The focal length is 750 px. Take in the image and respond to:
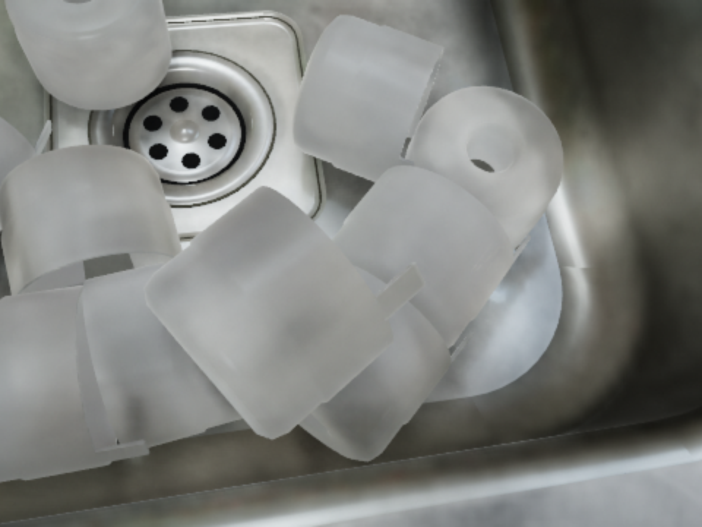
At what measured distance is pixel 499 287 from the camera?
0.906ft

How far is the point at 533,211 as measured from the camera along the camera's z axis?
24.6cm

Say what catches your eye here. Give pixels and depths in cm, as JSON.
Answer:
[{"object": "white cap", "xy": [344, 76], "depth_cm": 24.7}]

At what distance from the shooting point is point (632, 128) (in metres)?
0.263

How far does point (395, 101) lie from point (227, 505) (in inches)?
5.87

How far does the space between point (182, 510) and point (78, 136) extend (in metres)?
0.190

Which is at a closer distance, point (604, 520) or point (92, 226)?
point (604, 520)

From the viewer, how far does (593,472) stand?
0.473 ft

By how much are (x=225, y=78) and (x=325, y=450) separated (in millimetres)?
152

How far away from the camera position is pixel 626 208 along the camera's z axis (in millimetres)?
270

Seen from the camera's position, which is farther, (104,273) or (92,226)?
(104,273)

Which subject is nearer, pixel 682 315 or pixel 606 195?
pixel 682 315

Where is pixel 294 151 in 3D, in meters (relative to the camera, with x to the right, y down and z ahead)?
(-0.022, -0.044, 0.292)

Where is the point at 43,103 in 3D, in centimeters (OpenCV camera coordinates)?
(-11.7, -6.1, 28.7)

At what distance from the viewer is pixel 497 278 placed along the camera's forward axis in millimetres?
241

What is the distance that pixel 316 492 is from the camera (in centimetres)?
14.0

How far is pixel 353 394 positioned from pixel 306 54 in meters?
0.158

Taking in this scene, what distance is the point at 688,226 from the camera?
0.237 meters
